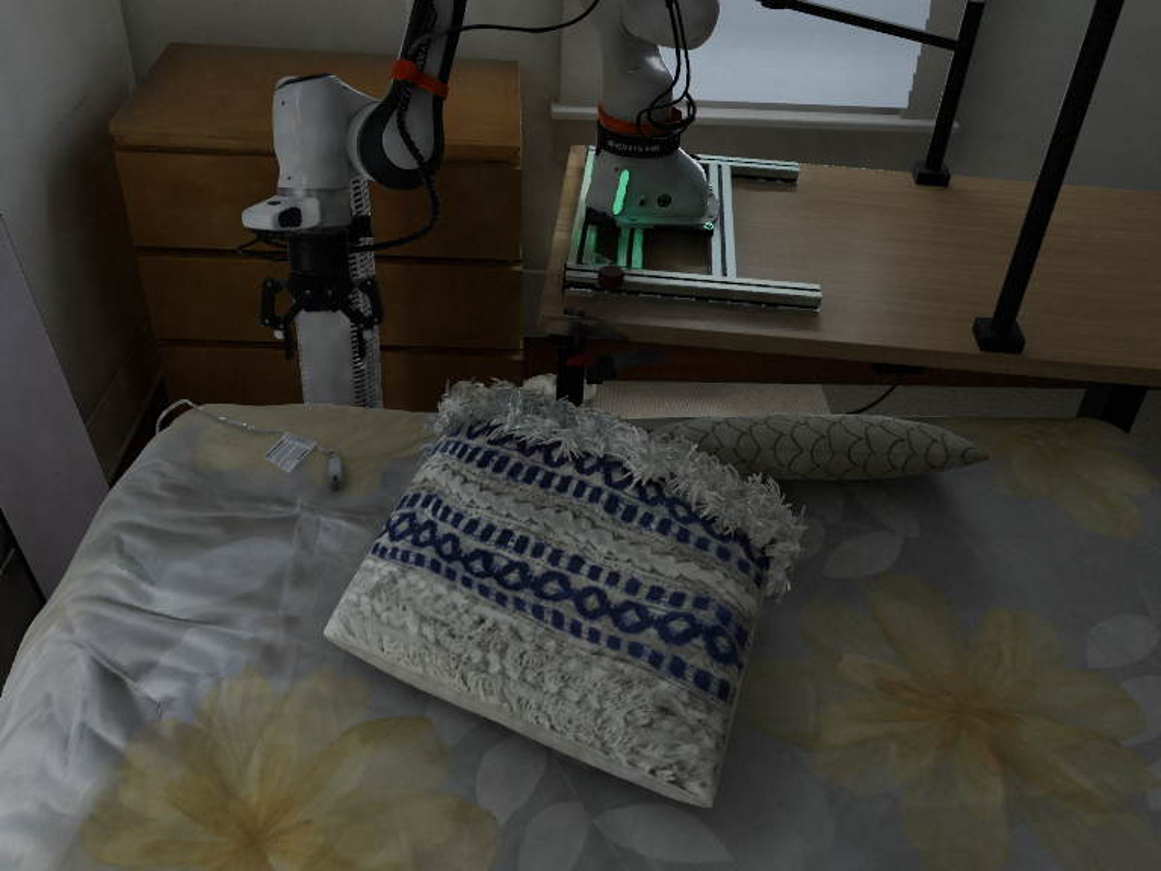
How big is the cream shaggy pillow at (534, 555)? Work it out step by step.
Actual size ≈ 41.0 cm
Endpoints: (402, 496), (749, 651)
Size in the image = √((749 - 402)² + (651 - 496)²) = 380 px
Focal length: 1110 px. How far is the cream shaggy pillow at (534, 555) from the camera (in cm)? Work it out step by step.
Depth = focal length · actual size / size in the image = 1110 · 41.0 / 380 = 119.8 cm
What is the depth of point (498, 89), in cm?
236.6
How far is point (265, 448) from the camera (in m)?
1.47
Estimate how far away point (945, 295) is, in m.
1.74
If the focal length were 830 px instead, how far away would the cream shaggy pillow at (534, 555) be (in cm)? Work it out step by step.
Depth = focal length · actual size / size in the image = 830 · 41.0 / 380 = 89.6 cm
